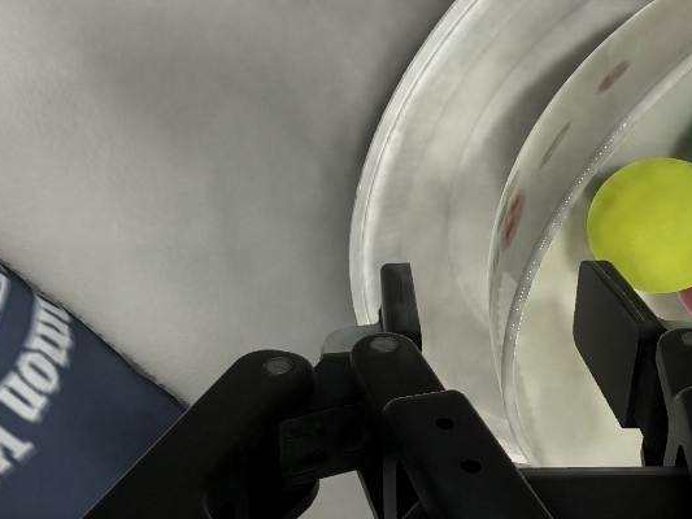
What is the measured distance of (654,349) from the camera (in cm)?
13.1

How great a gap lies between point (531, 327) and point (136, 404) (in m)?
0.134

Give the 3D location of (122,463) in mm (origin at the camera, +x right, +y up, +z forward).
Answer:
(-73, -67, 236)

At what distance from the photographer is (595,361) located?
0.156 meters

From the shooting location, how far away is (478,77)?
194 mm

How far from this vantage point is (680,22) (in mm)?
143

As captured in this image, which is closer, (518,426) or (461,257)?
(518,426)

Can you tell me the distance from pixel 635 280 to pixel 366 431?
115 millimetres

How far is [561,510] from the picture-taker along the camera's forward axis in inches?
3.55

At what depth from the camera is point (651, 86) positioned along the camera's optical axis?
136 mm

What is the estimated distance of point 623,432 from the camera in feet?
0.783

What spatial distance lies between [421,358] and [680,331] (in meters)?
0.047

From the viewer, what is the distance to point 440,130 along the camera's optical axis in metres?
0.198

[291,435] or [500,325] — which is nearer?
[291,435]

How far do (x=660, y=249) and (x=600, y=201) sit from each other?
22 millimetres

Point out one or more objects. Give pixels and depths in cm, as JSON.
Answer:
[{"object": "yellow ball", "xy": [669, 201], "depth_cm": 19.2}]

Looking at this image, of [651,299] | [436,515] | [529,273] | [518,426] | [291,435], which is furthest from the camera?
[651,299]

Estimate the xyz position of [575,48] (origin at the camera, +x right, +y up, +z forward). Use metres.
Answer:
(0.067, 0.061, 0.208)
